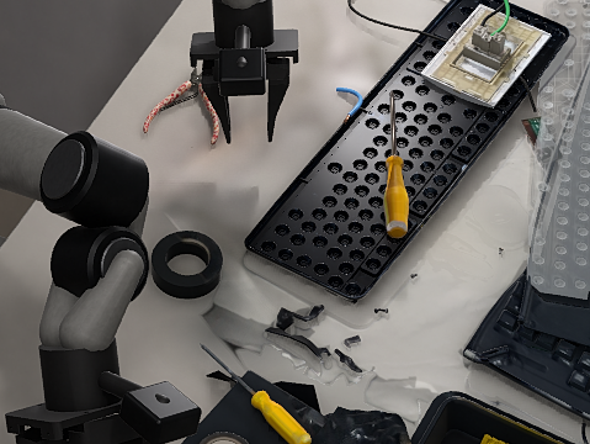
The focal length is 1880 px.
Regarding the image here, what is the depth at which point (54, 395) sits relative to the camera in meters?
1.356

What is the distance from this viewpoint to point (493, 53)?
6.296ft

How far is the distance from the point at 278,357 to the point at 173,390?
386mm

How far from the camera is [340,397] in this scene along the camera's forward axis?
1.679 meters

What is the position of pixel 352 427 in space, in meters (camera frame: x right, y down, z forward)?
(0.049, 0.174, 1.599)

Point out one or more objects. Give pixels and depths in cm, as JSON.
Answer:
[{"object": "black keyboard", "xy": [546, 364], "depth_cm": 169.5}, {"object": "white wall plate", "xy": [460, 73], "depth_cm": 191.4}]

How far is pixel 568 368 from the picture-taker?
1694 millimetres

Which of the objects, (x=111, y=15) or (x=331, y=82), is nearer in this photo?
(x=331, y=82)

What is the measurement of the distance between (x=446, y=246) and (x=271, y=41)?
0.840 ft

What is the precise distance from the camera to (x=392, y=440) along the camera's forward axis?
1.578 meters

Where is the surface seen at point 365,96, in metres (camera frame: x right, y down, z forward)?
(0.071, -0.126, 1.902)

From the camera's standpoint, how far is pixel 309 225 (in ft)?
5.890

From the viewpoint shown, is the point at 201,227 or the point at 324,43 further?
the point at 324,43

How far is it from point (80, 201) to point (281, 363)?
1.337ft

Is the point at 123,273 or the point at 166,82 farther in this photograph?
the point at 166,82

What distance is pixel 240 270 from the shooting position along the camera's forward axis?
1766mm

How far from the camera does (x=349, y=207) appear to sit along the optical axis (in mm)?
1812

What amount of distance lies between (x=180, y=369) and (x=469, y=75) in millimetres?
455
